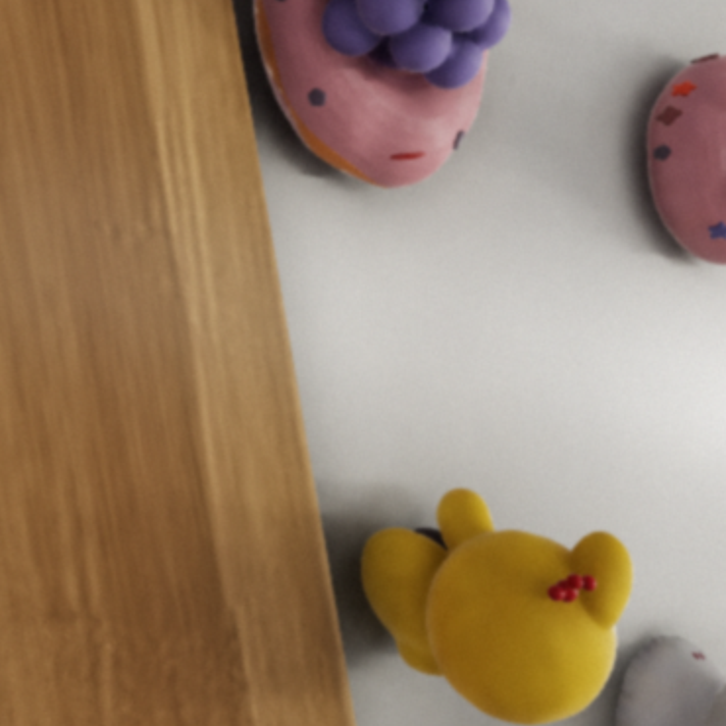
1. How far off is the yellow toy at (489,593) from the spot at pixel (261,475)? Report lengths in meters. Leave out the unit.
0.045
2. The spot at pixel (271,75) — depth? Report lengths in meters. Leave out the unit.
0.172
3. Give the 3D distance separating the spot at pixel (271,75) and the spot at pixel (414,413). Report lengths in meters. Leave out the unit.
0.084
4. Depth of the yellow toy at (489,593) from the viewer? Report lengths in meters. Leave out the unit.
0.165
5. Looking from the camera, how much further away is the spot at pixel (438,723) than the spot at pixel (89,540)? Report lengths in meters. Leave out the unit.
0.069
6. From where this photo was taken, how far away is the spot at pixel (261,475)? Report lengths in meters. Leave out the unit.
0.167
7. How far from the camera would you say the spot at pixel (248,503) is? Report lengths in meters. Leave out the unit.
0.166
